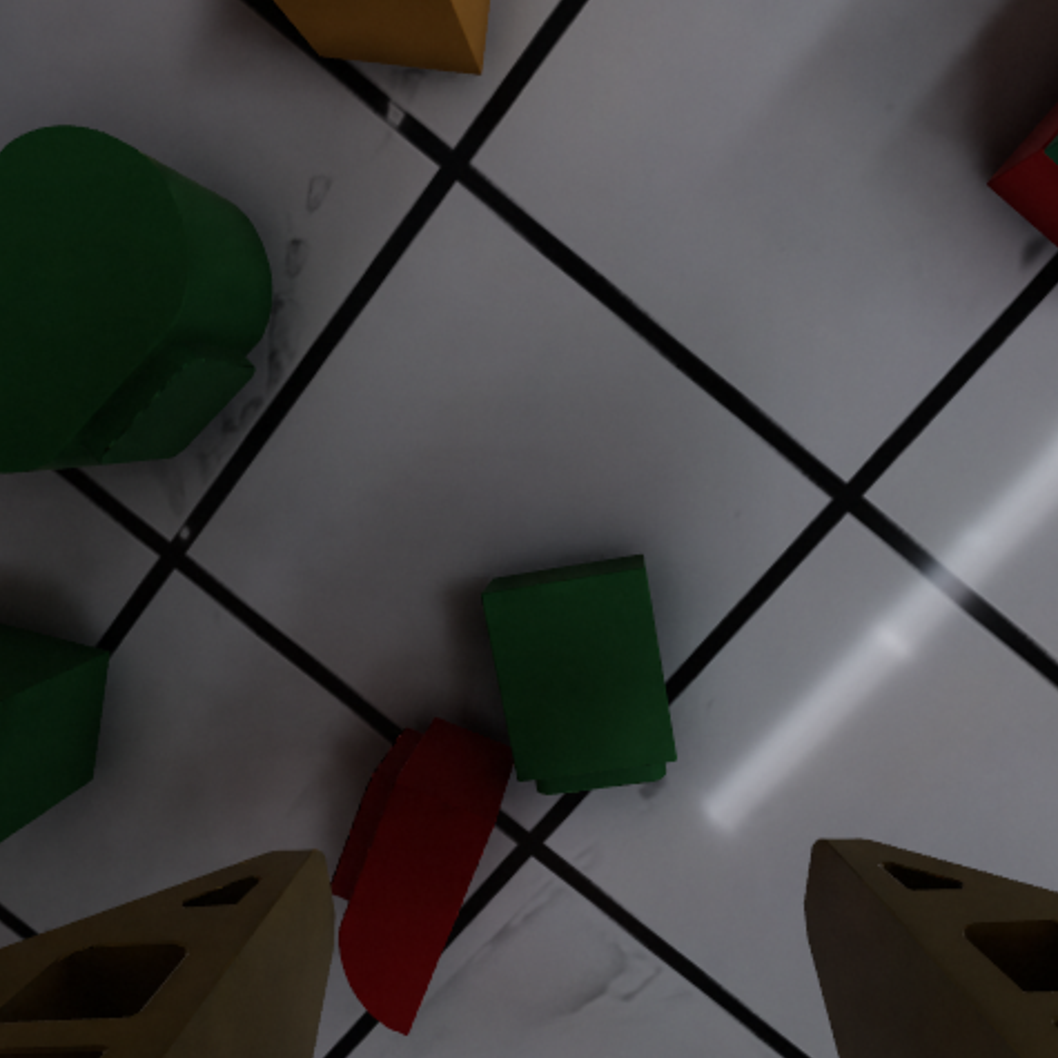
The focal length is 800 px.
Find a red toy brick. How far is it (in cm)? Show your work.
Position in the image: (442, 809)
Endpoints: (345, 845), (465, 894)
Span in pixels = √((465 − 345)² + (894 − 845)²) = 130 px
True span ≈ 2.4 cm
Depth = focal length × true span / span in pixels = 800 × 2.4 / 130 = 14.8 cm
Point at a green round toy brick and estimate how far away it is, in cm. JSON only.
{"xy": [145, 328], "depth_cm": 13.1}
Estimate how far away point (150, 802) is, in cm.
18.2
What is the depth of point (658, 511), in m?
0.16
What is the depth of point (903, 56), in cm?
14.4
